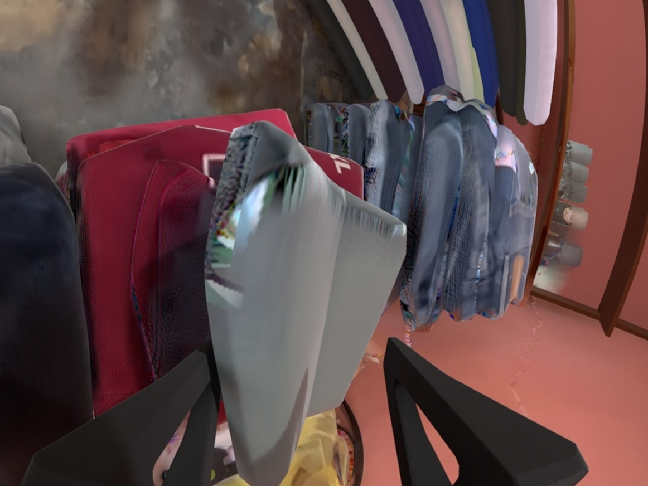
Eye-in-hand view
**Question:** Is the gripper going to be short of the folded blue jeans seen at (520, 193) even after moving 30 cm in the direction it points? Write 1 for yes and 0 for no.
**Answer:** 0

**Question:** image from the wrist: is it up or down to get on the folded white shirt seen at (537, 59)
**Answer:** up

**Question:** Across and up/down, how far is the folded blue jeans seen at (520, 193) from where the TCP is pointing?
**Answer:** right by 22.5 cm; up by 0.8 cm

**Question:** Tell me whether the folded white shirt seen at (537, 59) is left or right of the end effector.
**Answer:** right

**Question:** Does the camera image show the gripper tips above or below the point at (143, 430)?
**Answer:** above

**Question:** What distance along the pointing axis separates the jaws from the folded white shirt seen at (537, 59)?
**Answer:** approx. 15.7 cm

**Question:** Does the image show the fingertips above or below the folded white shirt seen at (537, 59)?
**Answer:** below

